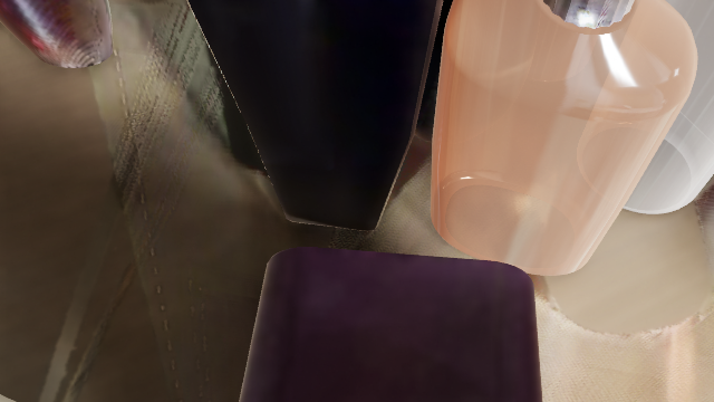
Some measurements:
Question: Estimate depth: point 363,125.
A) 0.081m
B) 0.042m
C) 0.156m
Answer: C)

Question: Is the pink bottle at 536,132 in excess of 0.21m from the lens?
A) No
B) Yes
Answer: A)

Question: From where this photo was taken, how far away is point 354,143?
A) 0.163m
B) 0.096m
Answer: A)

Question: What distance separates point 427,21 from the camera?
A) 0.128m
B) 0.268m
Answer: A)

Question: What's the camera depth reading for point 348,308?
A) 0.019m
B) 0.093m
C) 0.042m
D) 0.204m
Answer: B)

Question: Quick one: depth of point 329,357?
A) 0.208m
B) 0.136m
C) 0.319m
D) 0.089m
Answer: D)

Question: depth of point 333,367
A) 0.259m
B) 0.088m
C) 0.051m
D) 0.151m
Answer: B)

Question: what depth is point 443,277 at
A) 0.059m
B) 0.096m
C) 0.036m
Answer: B)

